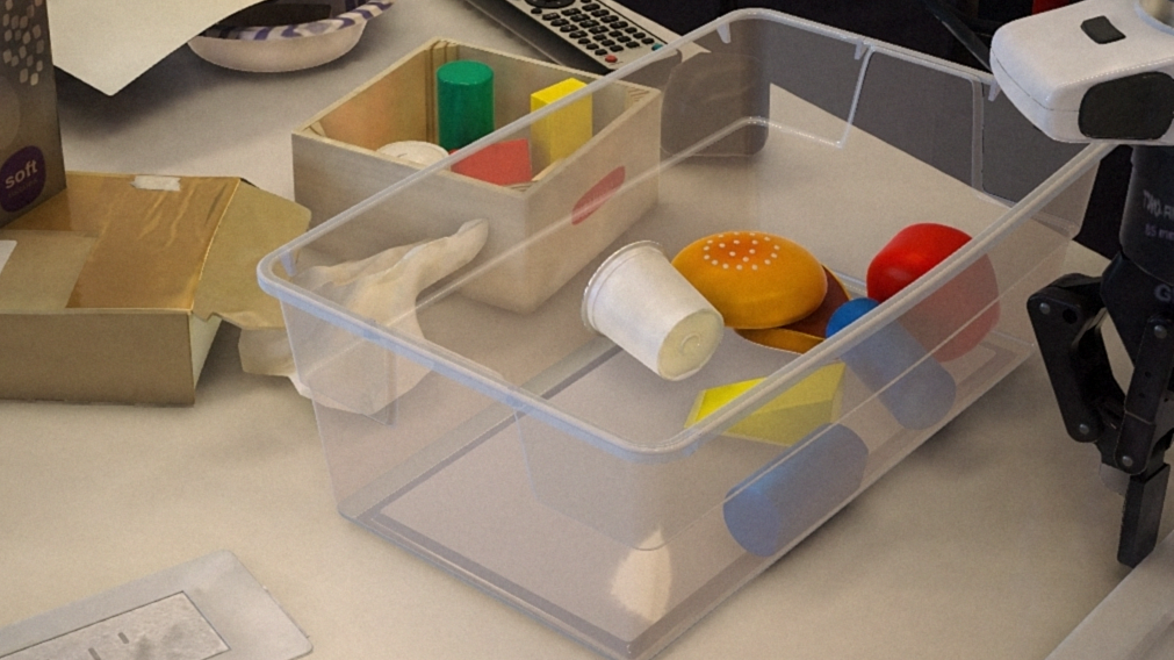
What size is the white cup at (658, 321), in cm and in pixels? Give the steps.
Actual span ≈ 6.3 cm
Edge pixels: (601, 264), (703, 366)
Span in the image = √((703 - 601)² + (366 - 264)²) = 144 px
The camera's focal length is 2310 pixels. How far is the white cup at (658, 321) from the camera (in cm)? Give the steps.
Distance from the camera = focal length · actual span / span in the image = 2310 · 6.3 / 144 = 101.1 cm
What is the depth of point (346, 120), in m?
1.131
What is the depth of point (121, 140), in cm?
123.3
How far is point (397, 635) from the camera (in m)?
0.855
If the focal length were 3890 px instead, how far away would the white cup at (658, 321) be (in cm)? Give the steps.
Distance from the camera = focal length · actual span / span in the image = 3890 · 6.3 / 144 = 170.2 cm
